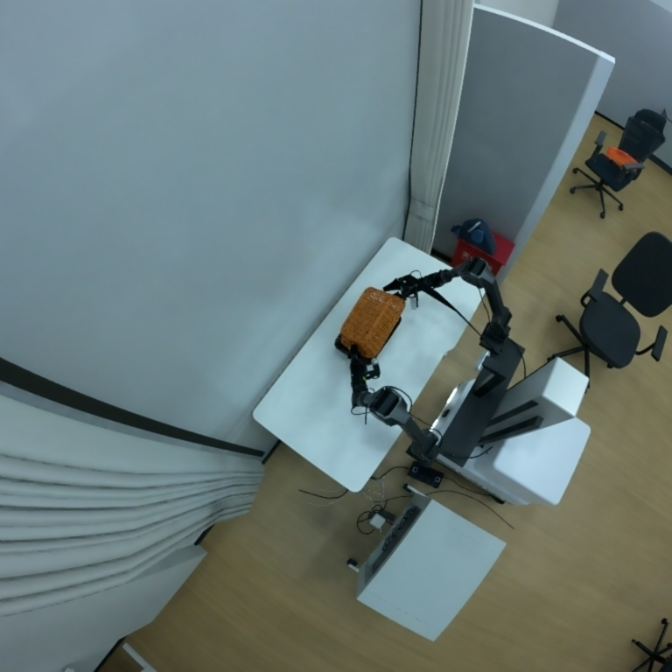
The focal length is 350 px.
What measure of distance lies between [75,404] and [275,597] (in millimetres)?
1940

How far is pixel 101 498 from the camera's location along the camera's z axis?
0.618 metres

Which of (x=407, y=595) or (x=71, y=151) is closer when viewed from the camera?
(x=71, y=151)

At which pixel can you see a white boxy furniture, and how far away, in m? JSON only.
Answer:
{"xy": [408, 581], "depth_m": 1.289}

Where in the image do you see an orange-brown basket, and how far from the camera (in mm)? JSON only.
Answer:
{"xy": [354, 339], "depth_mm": 1400}

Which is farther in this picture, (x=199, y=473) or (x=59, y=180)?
(x=199, y=473)

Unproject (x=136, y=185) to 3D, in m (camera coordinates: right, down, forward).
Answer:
(-0.365, -0.275, 0.522)

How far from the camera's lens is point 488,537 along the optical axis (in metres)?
1.328

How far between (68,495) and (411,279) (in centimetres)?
135.3

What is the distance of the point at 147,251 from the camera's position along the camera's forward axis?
63.4 cm

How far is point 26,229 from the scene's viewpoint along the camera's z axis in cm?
37.6

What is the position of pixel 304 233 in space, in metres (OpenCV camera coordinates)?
(-0.107, -0.344, 1.130)

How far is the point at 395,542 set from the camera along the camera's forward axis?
1.640 metres

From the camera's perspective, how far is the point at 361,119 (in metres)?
1.000

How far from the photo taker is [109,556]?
0.606 m

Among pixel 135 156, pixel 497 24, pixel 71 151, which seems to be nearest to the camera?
pixel 71 151

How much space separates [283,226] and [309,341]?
737 mm

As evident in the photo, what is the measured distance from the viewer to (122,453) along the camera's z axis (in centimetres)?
75.1

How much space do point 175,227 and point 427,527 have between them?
4.979 ft
